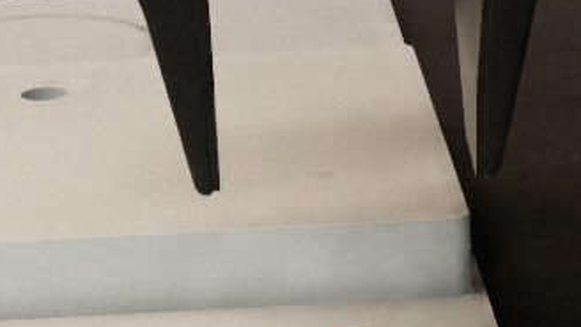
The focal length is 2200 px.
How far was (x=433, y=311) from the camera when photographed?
35.7 centimetres

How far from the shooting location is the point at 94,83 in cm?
43.9

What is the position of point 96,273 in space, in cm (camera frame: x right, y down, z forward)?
(-3.2, 1.8, 35.8)

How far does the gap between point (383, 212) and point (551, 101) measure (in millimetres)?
130

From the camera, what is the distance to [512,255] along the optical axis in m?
0.40

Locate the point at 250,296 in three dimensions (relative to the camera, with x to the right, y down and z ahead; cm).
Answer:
(-0.7, 2.2, 36.1)

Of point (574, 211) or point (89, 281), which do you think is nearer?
point (89, 281)

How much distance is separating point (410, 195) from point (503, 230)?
0.145ft

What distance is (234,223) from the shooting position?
359mm

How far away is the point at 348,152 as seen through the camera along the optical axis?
15.40 inches

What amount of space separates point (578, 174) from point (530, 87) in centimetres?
6.0

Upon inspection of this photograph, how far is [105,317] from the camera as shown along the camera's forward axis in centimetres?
36.0

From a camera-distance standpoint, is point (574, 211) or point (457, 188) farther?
point (574, 211)

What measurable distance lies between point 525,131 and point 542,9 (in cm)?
10.1

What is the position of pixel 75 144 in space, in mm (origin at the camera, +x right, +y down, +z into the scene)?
(-39, -4, 403)

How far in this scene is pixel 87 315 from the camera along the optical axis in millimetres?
361

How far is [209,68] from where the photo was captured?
268 mm

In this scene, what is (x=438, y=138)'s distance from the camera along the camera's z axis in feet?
1.30

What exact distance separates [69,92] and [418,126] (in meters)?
0.07
